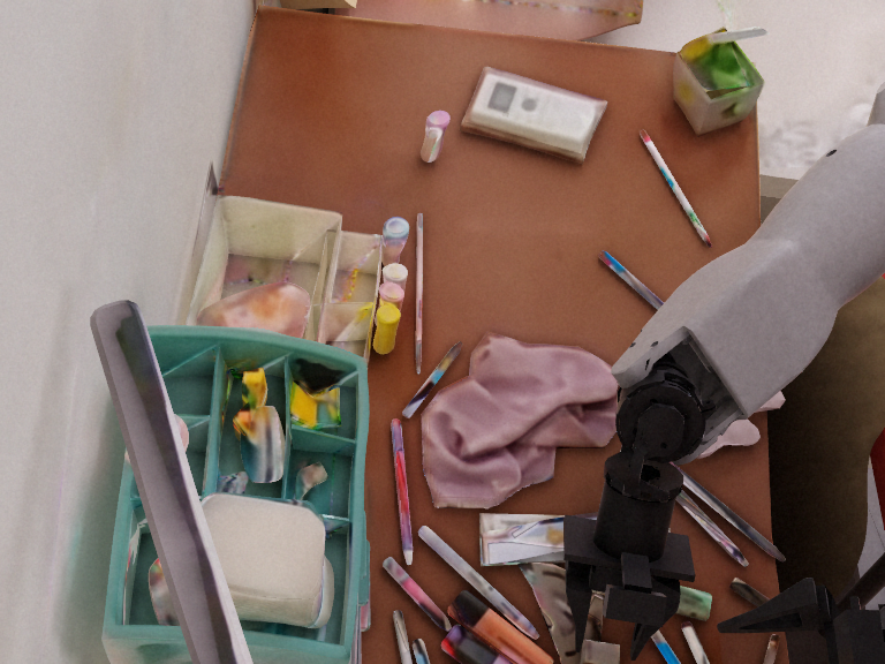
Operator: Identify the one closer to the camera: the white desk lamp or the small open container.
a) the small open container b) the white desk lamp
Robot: b
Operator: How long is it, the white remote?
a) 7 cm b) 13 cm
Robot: b
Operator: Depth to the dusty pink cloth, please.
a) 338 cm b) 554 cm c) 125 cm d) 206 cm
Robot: c
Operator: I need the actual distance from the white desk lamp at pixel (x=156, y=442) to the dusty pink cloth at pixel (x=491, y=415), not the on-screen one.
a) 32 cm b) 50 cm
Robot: b
